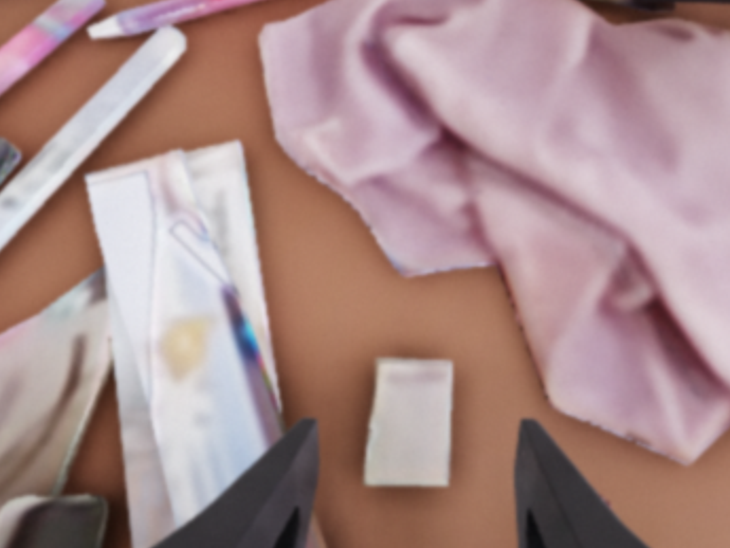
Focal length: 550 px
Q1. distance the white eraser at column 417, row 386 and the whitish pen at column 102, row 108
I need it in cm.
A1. It comes to 14.1 cm.

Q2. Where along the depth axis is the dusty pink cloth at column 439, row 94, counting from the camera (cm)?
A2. Depth: 17.4 cm.

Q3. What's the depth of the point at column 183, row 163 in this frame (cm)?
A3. Depth: 18.6 cm.

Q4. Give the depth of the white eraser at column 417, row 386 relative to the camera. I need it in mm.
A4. 151 mm, roughly.

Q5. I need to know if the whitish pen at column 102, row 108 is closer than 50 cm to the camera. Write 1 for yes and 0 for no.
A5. 1

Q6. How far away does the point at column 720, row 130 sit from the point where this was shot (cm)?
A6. Roughly 16.6 cm from the viewpoint.

